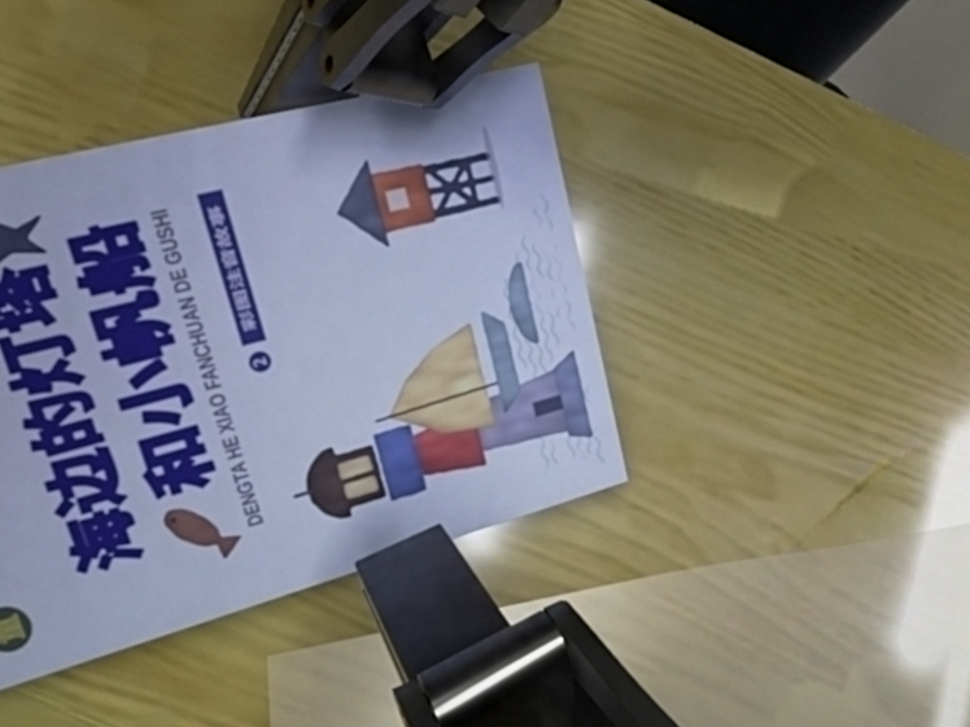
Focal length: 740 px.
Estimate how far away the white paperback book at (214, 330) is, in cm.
22.5
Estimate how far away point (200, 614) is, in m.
0.23
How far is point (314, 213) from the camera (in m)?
0.22
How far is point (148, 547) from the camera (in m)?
0.22
